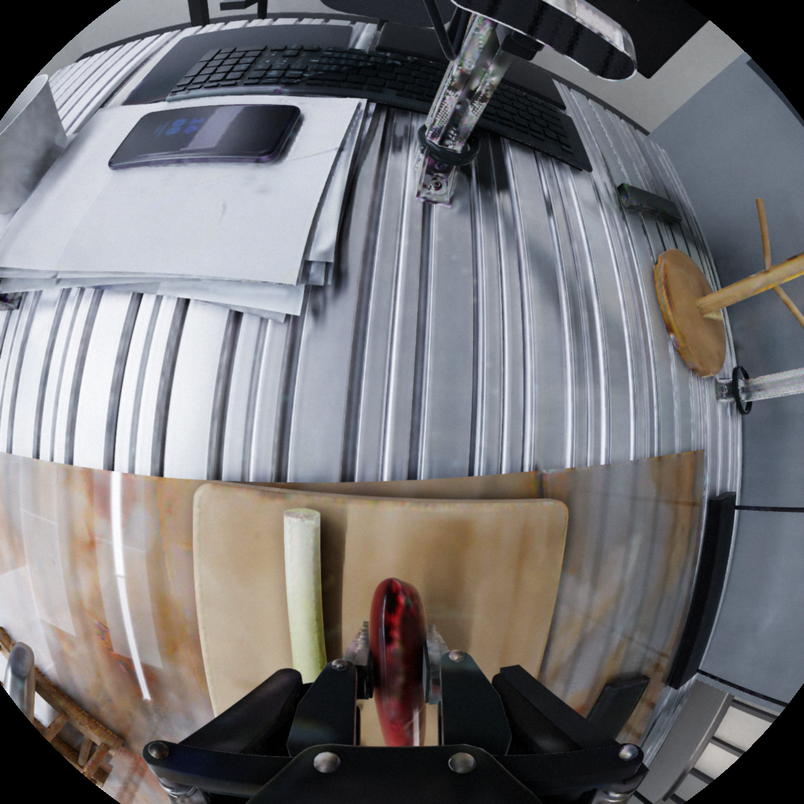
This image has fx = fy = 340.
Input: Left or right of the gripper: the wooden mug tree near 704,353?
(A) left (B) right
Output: B
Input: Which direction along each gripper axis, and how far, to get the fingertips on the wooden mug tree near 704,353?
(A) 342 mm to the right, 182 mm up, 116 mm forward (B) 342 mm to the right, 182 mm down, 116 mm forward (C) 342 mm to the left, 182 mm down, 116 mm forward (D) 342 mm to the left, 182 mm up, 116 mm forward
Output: A
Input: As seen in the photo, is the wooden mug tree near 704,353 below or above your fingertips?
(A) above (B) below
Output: A
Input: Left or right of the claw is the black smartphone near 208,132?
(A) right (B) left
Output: B
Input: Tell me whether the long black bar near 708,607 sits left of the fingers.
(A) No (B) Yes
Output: A
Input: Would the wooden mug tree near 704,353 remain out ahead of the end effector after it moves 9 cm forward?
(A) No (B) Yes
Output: B
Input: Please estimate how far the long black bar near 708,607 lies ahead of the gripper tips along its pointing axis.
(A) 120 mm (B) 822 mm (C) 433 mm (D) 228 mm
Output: A
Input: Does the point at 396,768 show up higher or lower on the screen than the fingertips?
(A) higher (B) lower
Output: B
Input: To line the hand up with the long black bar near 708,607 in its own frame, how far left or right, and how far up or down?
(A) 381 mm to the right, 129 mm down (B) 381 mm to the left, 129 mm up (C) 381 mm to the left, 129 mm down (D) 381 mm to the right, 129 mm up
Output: A
